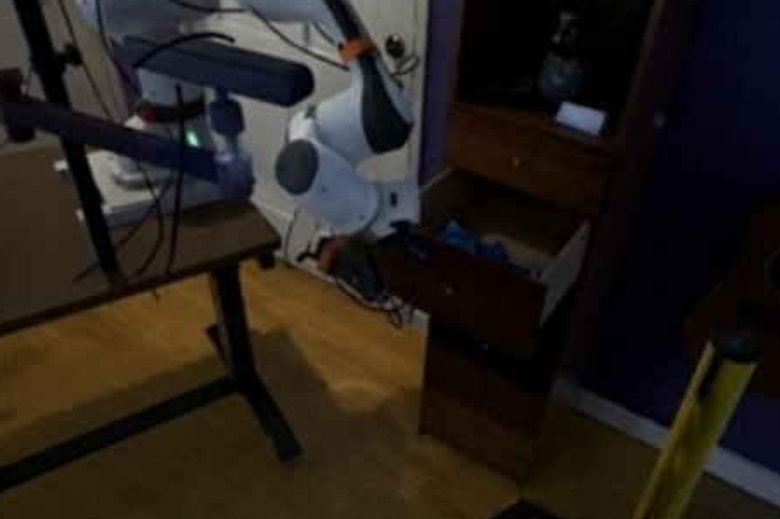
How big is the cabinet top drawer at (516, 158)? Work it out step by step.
Physical size ~ 35.3 cm
Opposite edges: (444, 134), (606, 188)
Size in the image = sqrt((606 - 444)**2 + (188 - 134)**2) = 171 px
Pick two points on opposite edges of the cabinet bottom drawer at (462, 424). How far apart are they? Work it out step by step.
Physical size ~ 34.7 cm
Opposite edges: (422, 404), (530, 459)
Size in the image = sqrt((530 - 422)**2 + (459 - 404)**2) = 121 px
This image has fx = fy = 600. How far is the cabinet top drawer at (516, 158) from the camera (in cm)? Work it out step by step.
Depth = focal length * physical size / size in the image = 600 * 35.3 / 171 = 123.9 cm
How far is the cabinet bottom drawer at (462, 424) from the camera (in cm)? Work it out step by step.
Depth = focal length * physical size / size in the image = 600 * 34.7 / 121 = 172.1 cm
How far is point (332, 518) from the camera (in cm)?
164.9
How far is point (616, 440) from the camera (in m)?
1.945
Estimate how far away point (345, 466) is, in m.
1.779
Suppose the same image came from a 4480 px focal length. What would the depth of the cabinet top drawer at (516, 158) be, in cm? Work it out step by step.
Depth = focal length * physical size / size in the image = 4480 * 35.3 / 171 = 924.8 cm
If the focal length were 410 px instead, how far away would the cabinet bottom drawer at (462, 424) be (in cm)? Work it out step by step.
Depth = focal length * physical size / size in the image = 410 * 34.7 / 121 = 117.6 cm
